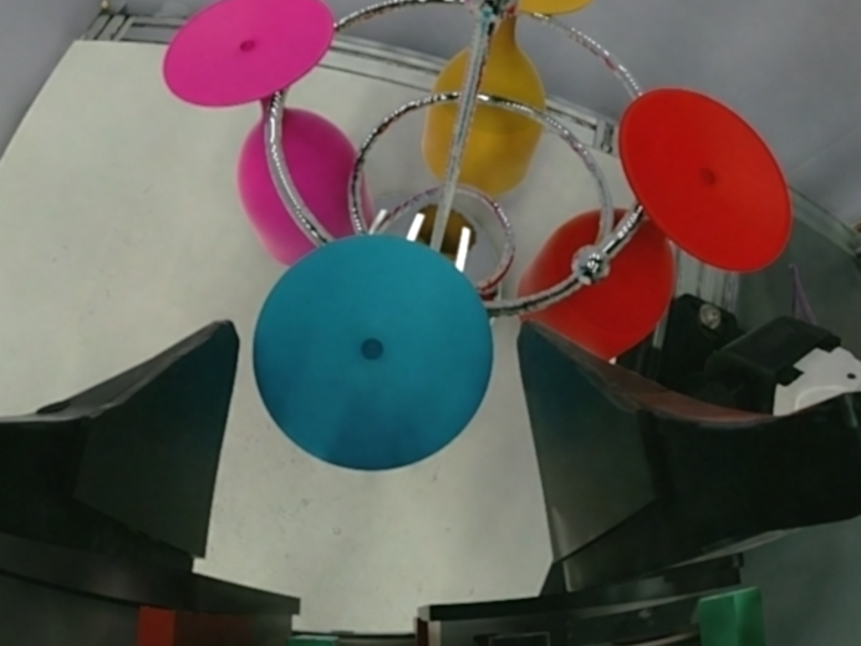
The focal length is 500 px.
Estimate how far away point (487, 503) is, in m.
0.376
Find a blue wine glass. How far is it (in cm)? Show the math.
Pixel: (329, 357)
Endpoints: (252, 352), (493, 352)
Span in pixels = 493 - 252 = 241 px
Real span ≈ 7.5 cm
Depth = focal length * real span / span in pixels = 500 * 7.5 / 241 = 15.6 cm
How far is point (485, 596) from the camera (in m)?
0.363
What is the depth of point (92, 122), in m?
0.450
